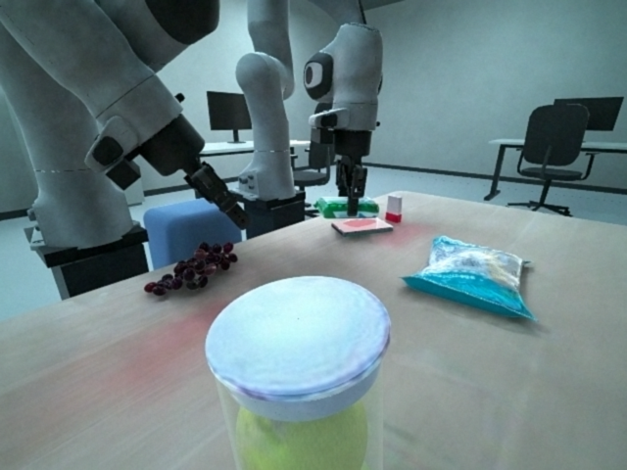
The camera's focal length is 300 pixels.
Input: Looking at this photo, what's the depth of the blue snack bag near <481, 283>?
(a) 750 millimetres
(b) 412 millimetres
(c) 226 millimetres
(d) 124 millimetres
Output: b
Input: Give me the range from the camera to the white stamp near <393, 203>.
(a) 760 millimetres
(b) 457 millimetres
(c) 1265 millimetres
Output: a
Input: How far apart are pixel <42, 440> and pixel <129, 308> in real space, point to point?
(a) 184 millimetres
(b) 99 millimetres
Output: a
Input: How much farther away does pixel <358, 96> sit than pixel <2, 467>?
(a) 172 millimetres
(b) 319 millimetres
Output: b
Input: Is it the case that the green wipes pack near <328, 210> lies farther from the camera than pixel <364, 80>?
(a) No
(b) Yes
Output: b
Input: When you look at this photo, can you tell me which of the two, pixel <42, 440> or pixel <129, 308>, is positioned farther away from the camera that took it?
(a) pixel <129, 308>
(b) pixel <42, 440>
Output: a
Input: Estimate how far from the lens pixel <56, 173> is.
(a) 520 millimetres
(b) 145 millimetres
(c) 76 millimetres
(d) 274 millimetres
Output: a
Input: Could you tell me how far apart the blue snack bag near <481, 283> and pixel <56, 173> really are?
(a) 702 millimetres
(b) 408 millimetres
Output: a
